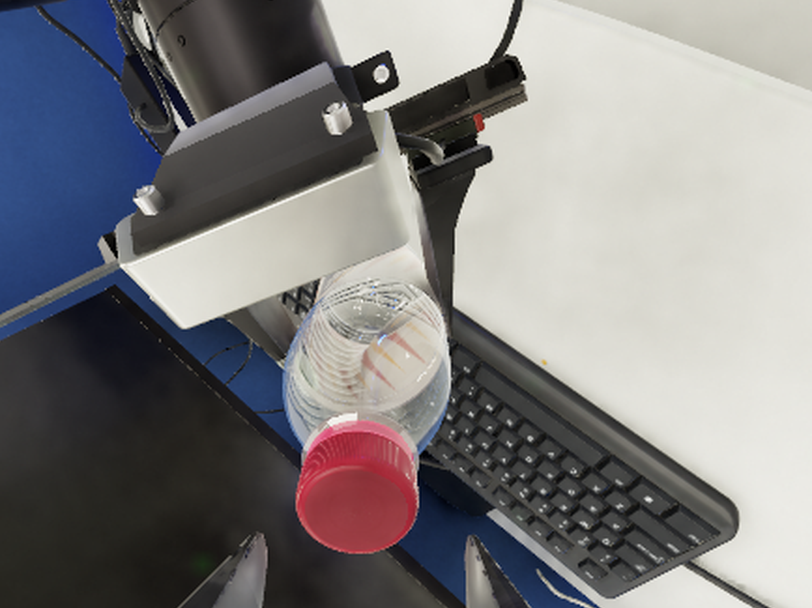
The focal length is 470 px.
Is the gripper currently to the right of the clear plastic bottle @ [335, 365], so that it must move left?
[A] No [B] Yes
B
Is the gripper currently to the right of the black keyboard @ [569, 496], so that it must move left?
[A] No [B] Yes
A
Question for the scene: gripper goes 10 cm ahead in its facing direction — is the clear plastic bottle @ [335, 365] still beyond it?
[A] Yes [B] No
B
Looking at the wrist feed, should the fingers be moved up or down to point at the clear plastic bottle @ [335, 365]?
[A] down [B] up
B
Measured only along the gripper's pointing direction, how far away from the fingertips is the black keyboard?
[A] 39.0 cm [B] 11.9 cm [C] 6.6 cm [D] 21.6 cm
D
